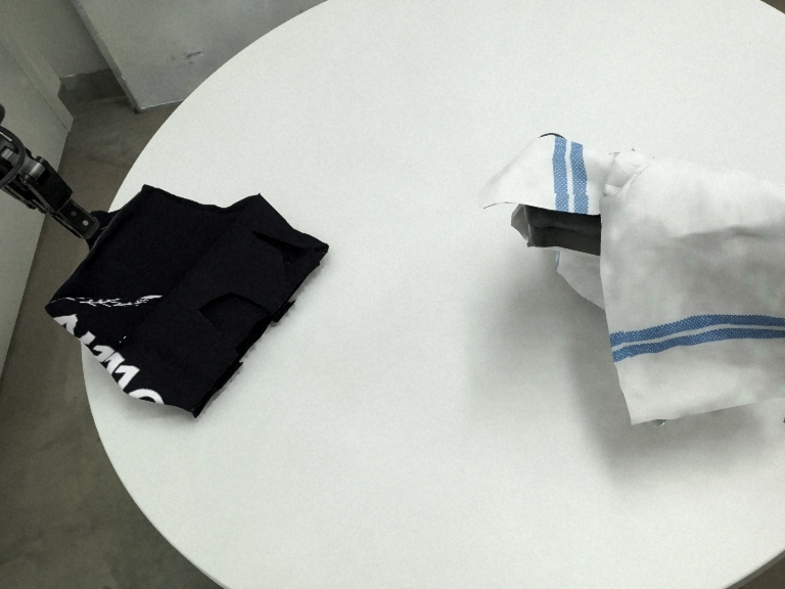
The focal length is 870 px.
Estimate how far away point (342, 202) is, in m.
0.982
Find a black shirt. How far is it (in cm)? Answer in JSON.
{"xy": [164, 319], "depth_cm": 85.8}
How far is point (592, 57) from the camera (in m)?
1.043
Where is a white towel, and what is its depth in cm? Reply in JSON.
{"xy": [675, 269], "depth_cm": 61.5}
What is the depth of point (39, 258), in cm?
200.0
